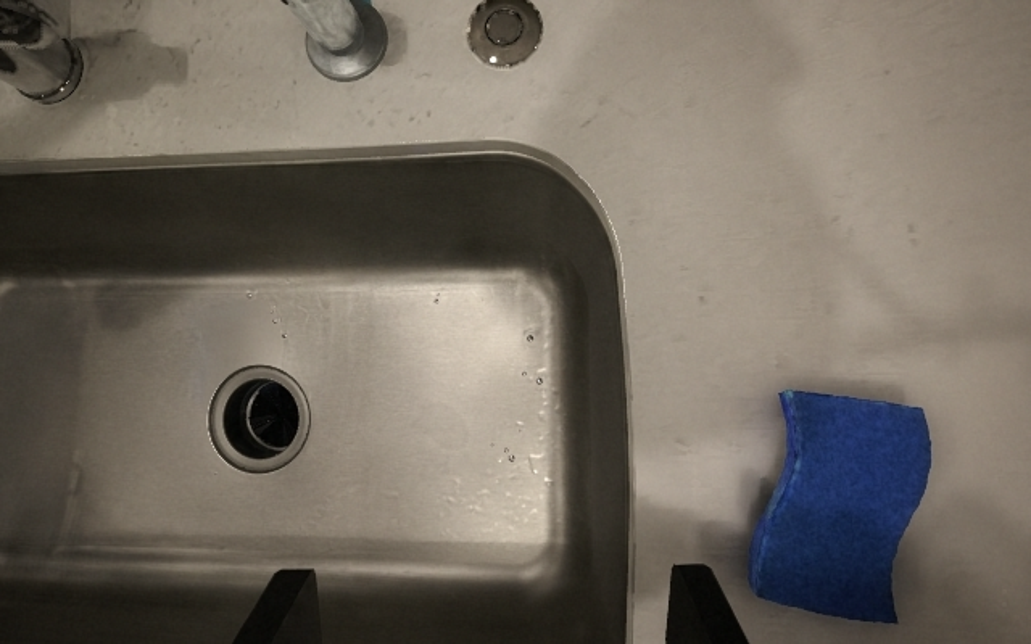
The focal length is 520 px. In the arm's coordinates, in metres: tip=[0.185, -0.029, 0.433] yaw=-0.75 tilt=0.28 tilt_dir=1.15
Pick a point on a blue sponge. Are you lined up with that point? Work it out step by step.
Blue sponge: at (851, 528)
Spot straight below the gripper: (550, 393)
Gap right in the image ≈ 0.160 m
Gap up in the image ≈ -0.042 m
Image right, in the arm's axes = (cos(yaw), sin(yaw)) = (cos(-0.75), sin(-0.75)) = (0.732, -0.682)
Image up, in the arm's axes = (-sin(yaw), cos(yaw)) = (0.682, 0.732)
Move = gap right * image right + gap up * image up = 0.160 * (0.732, -0.682) + (-0.042) * (0.682, 0.732) = (0.088, -0.140) m
New position = tip + move = (0.185, -0.029) + (0.088, -0.140) = (0.273, -0.169) m
Distance to move = sqrt(0.088^2 + (-0.140)^2) = 0.165 m
Lined up (within 0.02 m)? 0.165 >= 0.02, so no
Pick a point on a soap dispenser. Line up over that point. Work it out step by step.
Soap dispenser: at (363, 52)
Spot straight below the gripper: (550, 393)
Gap right in the image ≈ -0.109 m
Gap up in the image ≈ 0.230 m
Image right, in the arm's axes = (cos(yaw), sin(yaw)) = (cos(-0.75), sin(-0.75)) = (0.732, -0.682)
Image up, in the arm's axes = (-sin(yaw), cos(yaw)) = (0.682, 0.732)
Move = gap right * image right + gap up * image up = -0.109 * (0.732, -0.682) + 0.230 * (0.682, 0.732) = (0.077, 0.243) m
New position = tip + move = (0.185, -0.029) + (0.077, 0.243) = (0.262, 0.214) m
Distance to move = sqrt(0.077^2 + 0.243^2) = 0.255 m
Lined up before the move (within 0.02 m)? 0.255 >= 0.02, so no
